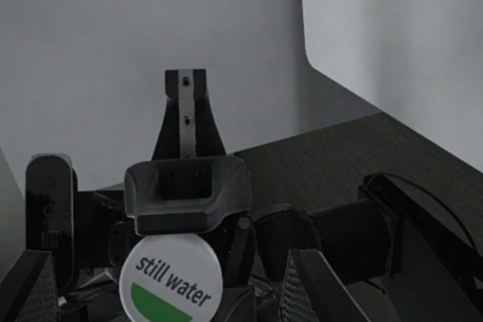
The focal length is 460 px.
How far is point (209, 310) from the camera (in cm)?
13.5
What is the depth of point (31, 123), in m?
0.772
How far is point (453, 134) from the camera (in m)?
0.455
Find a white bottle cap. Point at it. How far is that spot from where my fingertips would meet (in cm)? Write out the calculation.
Where the fingertips would meet: at (168, 284), depth ≈ 10.6 cm
White bottle cap: at (187, 276), depth ≈ 13.5 cm
Ahead = object depth − fingertip depth = 13.5 − 10.6 = 2.9 cm
Right of the fingertips ≈ 0.4 cm
Down from the fingertips ≈ 0.6 cm
Total distance = √(ahead² + right² + down²) = √(2.9² + 0.4² + 0.6²) = 3.0 cm
